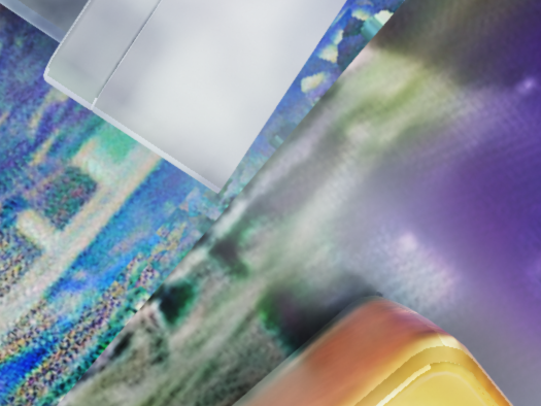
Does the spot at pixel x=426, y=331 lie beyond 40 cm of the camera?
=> No.
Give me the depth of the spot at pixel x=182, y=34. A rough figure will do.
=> 17 cm.
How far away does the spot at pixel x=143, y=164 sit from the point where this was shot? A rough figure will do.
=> 31 cm.
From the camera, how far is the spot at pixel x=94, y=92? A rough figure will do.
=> 17 cm.
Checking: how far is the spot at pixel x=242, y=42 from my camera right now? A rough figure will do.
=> 17 cm.
